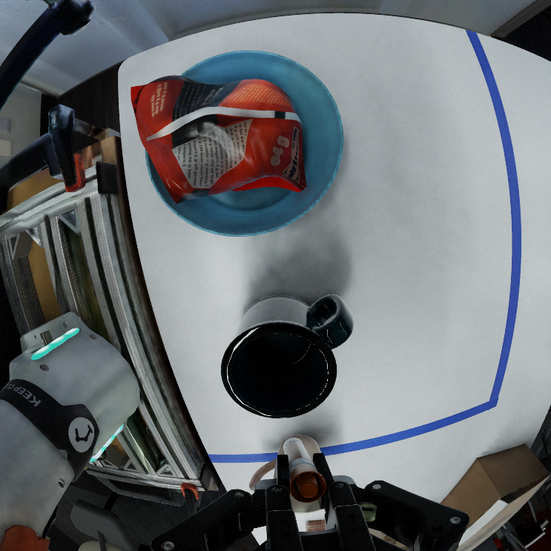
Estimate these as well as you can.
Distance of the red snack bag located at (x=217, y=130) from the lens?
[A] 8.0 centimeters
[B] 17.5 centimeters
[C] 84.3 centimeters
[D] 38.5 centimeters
B

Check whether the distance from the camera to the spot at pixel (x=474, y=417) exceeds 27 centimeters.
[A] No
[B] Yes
B

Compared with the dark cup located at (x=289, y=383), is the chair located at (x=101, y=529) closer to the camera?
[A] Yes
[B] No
B

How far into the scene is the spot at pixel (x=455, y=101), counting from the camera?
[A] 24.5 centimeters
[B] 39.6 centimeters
A

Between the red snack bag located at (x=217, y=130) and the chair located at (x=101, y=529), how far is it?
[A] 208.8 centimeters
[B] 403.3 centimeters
A

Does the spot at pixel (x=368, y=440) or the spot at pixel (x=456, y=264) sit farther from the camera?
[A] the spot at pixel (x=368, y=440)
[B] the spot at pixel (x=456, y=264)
A

